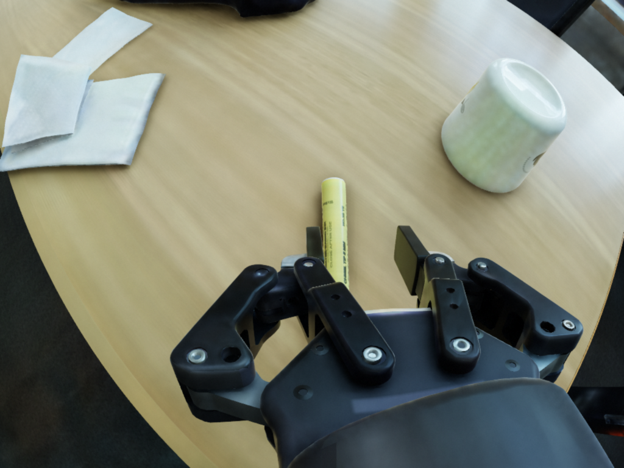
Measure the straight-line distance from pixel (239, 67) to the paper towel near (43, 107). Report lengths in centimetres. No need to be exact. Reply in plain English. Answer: My estimate is 23 cm.
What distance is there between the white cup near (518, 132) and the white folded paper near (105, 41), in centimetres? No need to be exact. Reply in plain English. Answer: About 48 cm.
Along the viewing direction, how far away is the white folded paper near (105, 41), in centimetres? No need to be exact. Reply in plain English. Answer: About 32 cm.
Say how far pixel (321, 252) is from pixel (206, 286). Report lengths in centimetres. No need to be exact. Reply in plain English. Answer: That's roughly 12 cm.
